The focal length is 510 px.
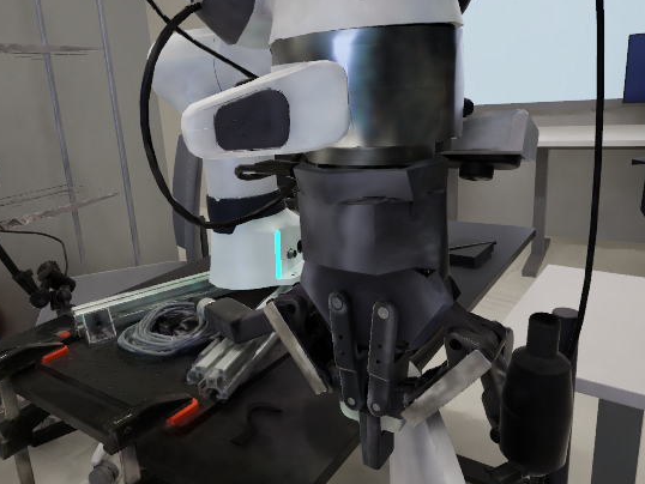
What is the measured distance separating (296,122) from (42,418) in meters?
0.681

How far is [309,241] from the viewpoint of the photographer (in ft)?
0.804

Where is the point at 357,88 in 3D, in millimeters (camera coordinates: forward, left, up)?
(200, -14, 61)

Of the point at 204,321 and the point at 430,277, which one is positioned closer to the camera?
the point at 430,277

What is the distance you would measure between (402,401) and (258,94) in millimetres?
172

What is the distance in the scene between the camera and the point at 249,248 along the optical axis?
2.513ft

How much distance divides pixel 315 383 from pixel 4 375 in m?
0.544

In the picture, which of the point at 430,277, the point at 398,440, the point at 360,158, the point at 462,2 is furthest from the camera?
the point at 398,440

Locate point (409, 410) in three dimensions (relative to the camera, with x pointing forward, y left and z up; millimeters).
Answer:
(260, -43, -84)

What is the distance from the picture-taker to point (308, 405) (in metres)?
0.588

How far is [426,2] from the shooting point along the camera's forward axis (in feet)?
0.645

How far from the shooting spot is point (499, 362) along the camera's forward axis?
40.8cm

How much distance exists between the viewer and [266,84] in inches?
7.80

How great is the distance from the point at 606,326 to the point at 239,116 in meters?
0.850

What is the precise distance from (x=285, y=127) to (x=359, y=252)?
64 millimetres

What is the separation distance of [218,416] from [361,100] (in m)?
0.470

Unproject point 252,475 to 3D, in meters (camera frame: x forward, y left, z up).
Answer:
(0.485, 0.067, -0.220)

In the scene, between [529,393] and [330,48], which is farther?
[529,393]

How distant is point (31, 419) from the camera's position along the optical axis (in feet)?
2.219

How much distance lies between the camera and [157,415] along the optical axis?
0.531 metres

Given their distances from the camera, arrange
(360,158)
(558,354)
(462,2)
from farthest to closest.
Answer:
1. (558,354)
2. (462,2)
3. (360,158)

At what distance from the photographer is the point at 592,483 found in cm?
89.5
